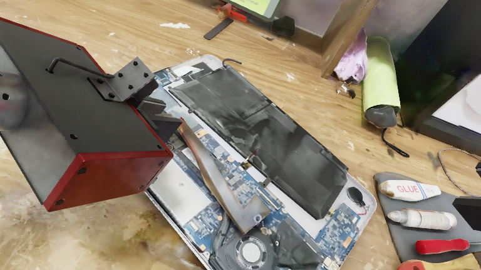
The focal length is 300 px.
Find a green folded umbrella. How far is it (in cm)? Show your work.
Pixel: (382, 87)
Edge pixels: (363, 101), (398, 95)
Apparent size = √((398 - 363)² + (101 - 95)²) = 36 px
Real size ≈ 6.1 cm
Distance = focal length × real size / apparent size = 300 × 6.1 / 36 = 50.8 cm
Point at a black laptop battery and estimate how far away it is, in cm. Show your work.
Pixel: (320, 175)
Edge pixels: (203, 75), (332, 204)
Apparent size = √((332 - 203)² + (204 - 75)²) = 182 px
Real size ≈ 25.4 cm
Distance = focal length × real size / apparent size = 300 × 25.4 / 182 = 41.9 cm
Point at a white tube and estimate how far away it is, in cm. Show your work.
Pixel: (428, 218)
Edge pixels: (387, 215), (456, 222)
Apparent size = √((456 - 387)² + (222 - 215)²) = 69 px
Real size ≈ 9.5 cm
Distance = focal length × real size / apparent size = 300 × 9.5 / 69 = 41.3 cm
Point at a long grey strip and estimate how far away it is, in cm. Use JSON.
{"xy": [206, 167], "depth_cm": 31.9}
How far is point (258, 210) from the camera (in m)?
0.304
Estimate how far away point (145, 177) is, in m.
0.228
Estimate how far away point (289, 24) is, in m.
0.623
